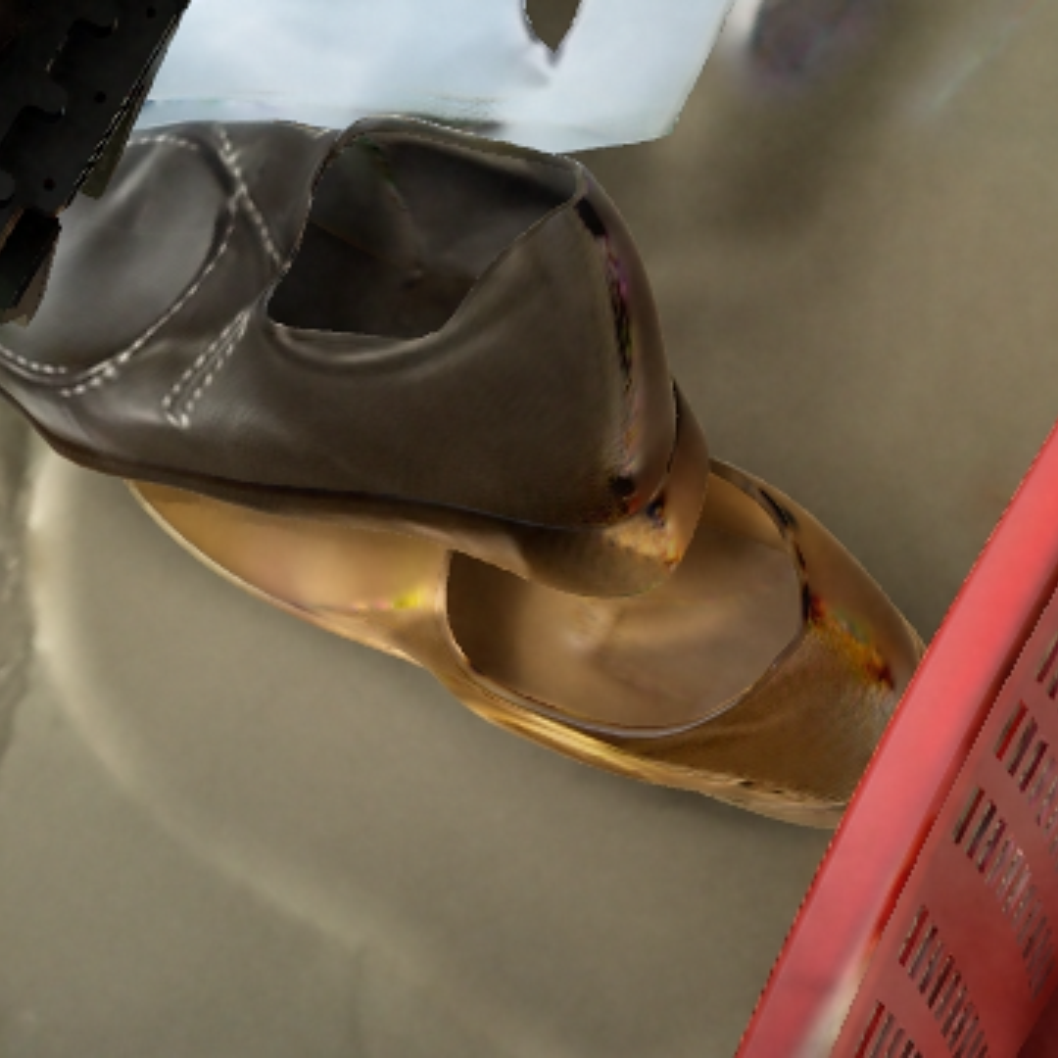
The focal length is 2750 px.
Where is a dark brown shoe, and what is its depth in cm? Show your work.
Location: (327, 283)
Edge pixels: (274, 513), (377, 115)
Span in pixels = √((377 - 274)² + (513 - 115)²) = 411 px
Actual span ≈ 11.5 cm
Distance = focal length × actual span / span in pixels = 2750 × 11.5 / 411 = 76.9 cm
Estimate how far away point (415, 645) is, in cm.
75.4
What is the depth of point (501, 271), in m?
0.672
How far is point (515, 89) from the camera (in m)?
0.764
